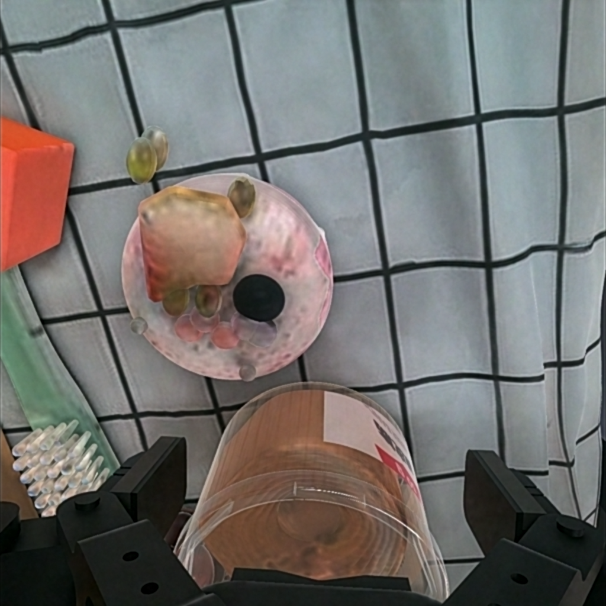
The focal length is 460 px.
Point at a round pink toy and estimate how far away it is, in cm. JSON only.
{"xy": [212, 259], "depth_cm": 12.3}
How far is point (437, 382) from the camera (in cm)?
18.8
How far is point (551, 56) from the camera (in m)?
0.153
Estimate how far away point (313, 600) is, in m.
0.075
